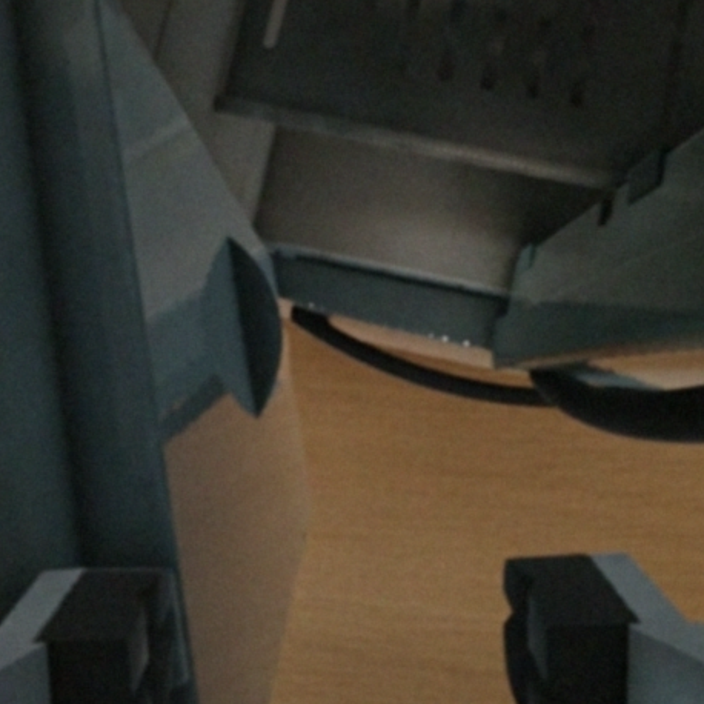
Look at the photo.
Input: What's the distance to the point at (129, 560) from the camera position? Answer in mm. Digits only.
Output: 110
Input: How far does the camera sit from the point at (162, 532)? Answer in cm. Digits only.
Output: 11.0
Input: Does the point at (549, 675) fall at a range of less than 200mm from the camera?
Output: Yes
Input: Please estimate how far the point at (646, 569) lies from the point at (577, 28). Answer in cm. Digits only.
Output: 52.8
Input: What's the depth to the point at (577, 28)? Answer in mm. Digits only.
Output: 285
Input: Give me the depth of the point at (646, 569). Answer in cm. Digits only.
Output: 65.6
